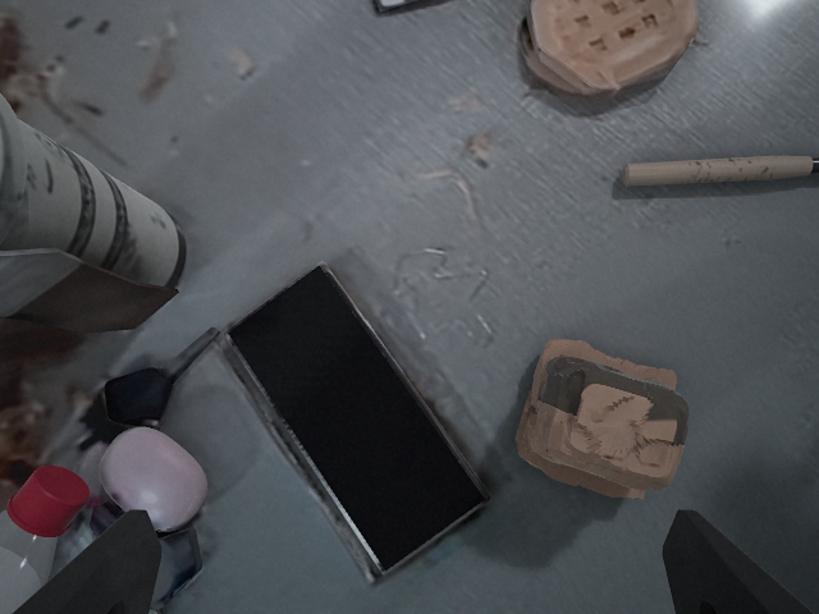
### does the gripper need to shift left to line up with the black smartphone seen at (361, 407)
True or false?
true

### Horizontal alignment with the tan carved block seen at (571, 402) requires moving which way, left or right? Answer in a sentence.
In the photo, the tan carved block seen at (571, 402) is found to the right of the gripper.

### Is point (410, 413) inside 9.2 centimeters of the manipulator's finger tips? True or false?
false

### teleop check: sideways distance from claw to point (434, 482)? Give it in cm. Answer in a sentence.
Measured sideways from the fingers, the position of point (434, 482) is 1.3 centimeters to the right.

